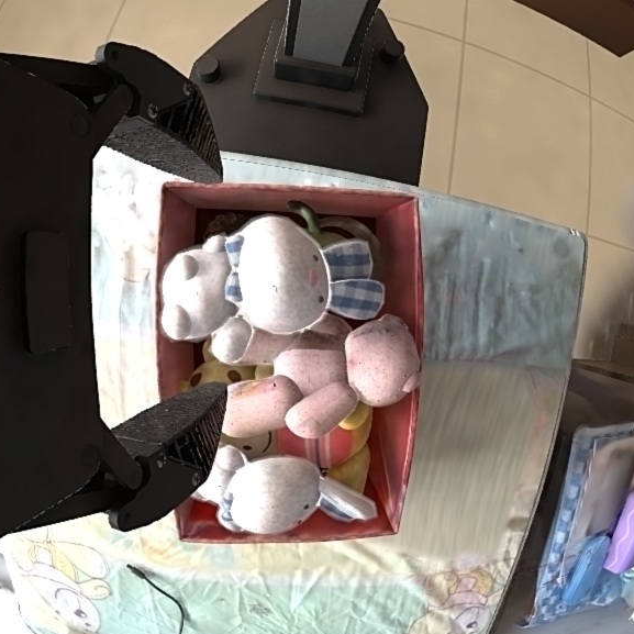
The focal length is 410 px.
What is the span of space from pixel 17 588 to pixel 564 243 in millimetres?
931

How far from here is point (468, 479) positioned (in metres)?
0.461

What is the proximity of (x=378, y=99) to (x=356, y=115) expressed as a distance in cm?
7.7

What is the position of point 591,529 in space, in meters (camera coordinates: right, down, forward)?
(0.440, 0.365, 0.504)

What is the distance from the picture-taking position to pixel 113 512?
0.097 meters

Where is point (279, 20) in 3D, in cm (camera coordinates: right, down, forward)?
(-11.2, -68.9, 77.9)

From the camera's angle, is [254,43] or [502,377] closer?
[502,377]

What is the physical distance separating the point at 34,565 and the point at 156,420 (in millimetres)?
538

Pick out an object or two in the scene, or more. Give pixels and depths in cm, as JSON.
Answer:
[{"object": "white plush rabbit", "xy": [276, 263], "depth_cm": 22.0}]

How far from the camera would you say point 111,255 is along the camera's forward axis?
1.276ft

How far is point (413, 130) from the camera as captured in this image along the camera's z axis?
2.855 ft

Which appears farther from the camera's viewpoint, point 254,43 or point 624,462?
point 254,43

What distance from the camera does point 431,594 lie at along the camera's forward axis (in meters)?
0.477

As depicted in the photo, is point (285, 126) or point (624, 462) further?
point (285, 126)

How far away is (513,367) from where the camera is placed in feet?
1.483

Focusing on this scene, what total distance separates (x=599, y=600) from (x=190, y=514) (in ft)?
2.661

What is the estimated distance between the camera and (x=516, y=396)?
457 millimetres

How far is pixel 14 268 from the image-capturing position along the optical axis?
0.057 meters
